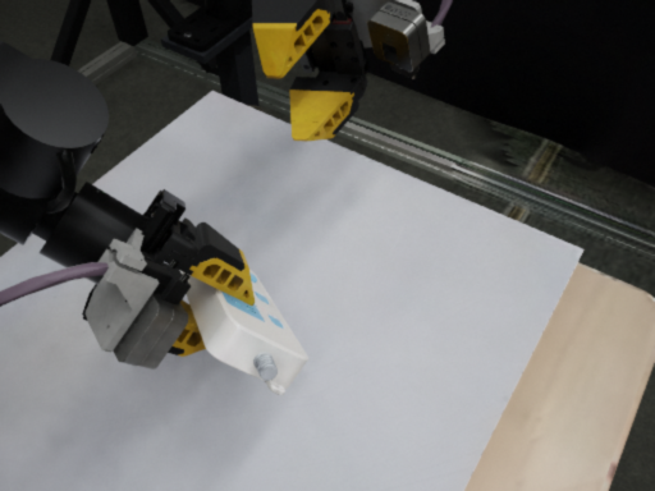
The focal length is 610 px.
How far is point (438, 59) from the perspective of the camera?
172.5cm

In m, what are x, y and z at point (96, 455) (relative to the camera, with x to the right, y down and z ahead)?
(-0.189, 0.172, 0.501)

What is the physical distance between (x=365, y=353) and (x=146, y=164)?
35.3 cm

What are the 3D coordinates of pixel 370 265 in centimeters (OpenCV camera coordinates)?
(4.4, 2.0, 62.2)

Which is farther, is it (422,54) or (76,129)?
(422,54)

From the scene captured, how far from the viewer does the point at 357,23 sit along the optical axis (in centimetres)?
51.6

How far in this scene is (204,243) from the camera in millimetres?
412

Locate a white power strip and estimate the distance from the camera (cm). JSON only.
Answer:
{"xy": [273, 358], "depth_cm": 41.2}

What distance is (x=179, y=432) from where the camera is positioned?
20.20 inches

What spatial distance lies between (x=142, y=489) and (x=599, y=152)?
1501 millimetres

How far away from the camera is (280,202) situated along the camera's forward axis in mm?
679

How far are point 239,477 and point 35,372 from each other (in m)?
0.214

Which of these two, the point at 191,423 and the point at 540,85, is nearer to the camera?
the point at 191,423

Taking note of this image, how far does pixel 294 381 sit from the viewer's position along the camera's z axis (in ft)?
1.777

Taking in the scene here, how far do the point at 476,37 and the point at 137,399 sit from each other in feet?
4.588

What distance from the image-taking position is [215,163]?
72.0cm

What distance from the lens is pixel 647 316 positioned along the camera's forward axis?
603 mm

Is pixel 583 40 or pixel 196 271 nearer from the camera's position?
pixel 196 271
